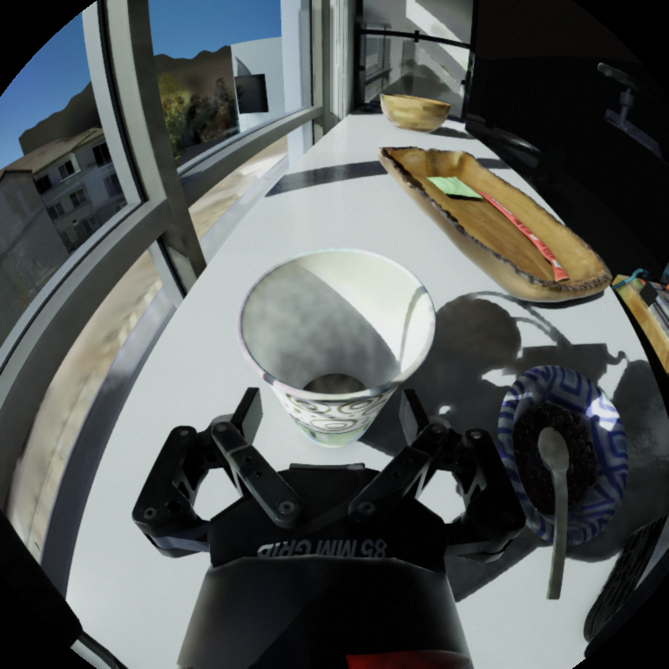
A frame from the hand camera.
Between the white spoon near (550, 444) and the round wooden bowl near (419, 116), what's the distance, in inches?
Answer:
44.8 inches.
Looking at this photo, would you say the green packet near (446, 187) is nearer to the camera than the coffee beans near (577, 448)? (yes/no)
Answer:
No.
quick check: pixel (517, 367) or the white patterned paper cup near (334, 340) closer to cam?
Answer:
The white patterned paper cup near (334, 340).
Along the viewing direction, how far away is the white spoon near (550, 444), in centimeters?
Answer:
18.0 centimeters.
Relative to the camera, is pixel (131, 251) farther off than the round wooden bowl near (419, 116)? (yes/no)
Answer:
No.
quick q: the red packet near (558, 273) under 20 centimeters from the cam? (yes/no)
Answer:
No.
